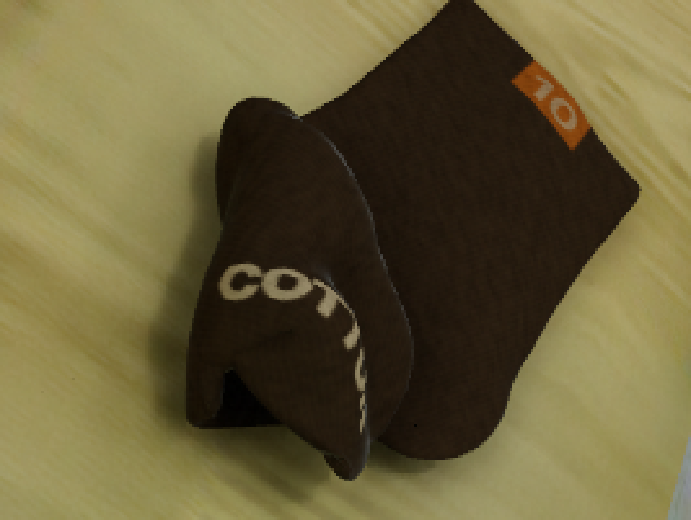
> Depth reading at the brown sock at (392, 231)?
13.2 inches.
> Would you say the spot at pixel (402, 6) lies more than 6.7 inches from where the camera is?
Yep.
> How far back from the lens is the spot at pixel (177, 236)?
12.3 inches.
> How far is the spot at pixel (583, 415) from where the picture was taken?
13.9 inches.
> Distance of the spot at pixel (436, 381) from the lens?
12.6 inches.
